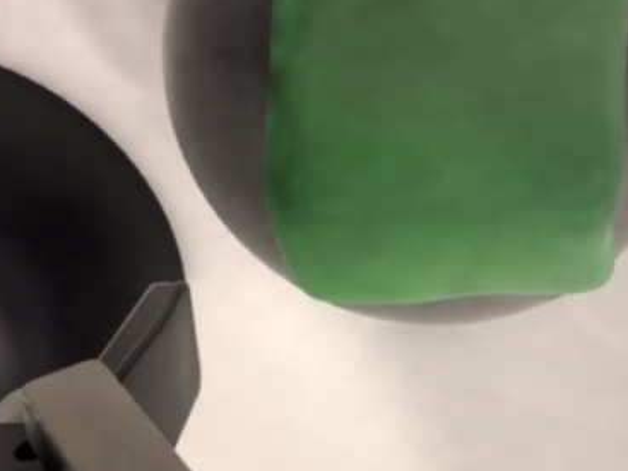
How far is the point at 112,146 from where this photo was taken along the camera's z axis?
316 mm

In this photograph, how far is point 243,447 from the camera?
0.367 metres

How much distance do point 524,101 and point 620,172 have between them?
2.5 centimetres

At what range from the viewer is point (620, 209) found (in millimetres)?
235

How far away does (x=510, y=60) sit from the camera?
183 mm

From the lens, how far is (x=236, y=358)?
0.350 meters

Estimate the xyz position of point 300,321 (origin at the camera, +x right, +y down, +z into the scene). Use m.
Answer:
(-0.004, 0.031, 0.339)

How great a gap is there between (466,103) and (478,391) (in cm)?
18.3

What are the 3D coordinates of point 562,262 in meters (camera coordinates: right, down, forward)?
(0.055, 0.006, 0.199)

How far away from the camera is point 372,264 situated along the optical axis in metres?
0.206

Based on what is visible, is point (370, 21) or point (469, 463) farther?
point (469, 463)

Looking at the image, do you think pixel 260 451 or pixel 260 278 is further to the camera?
pixel 260 451

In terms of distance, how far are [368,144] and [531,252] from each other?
4.3 centimetres

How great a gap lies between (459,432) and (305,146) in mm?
197

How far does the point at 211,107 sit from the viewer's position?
241 mm

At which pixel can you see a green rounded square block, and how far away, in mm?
(479,93), 182 mm

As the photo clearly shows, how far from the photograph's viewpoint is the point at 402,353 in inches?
13.32
